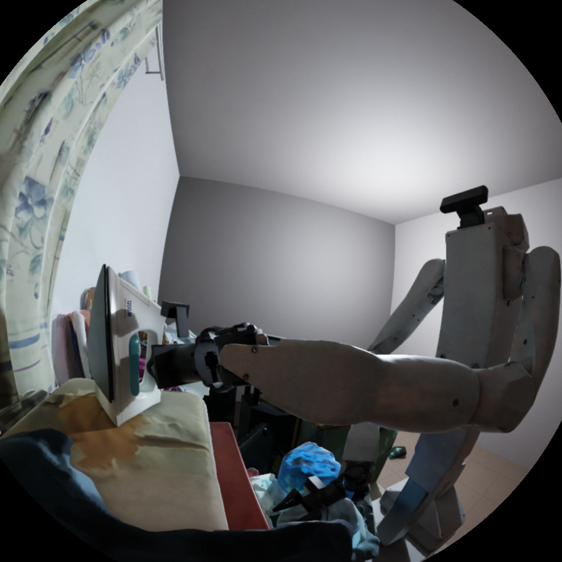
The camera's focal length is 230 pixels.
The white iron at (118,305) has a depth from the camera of 269 millimeters.
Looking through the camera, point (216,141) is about 1510 millimeters away.
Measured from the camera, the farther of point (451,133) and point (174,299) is point (174,299).
